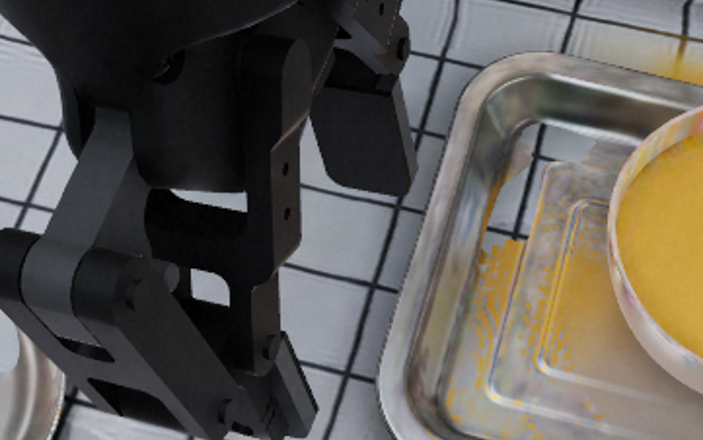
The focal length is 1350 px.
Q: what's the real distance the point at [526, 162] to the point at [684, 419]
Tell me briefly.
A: The point at [526, 162] and the point at [684, 419] are 12 centimeters apart.
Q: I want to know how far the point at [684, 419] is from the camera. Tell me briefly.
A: Along the camera's viewing axis, the point at [684, 419] is 49 centimeters out.
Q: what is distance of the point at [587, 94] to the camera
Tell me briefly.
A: The camera sees the point at [587, 94] at a depth of 55 centimeters.
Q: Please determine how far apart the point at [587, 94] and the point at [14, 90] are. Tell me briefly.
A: The distance from the point at [587, 94] to the point at [14, 90] is 24 centimeters.
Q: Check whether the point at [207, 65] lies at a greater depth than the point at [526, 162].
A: no
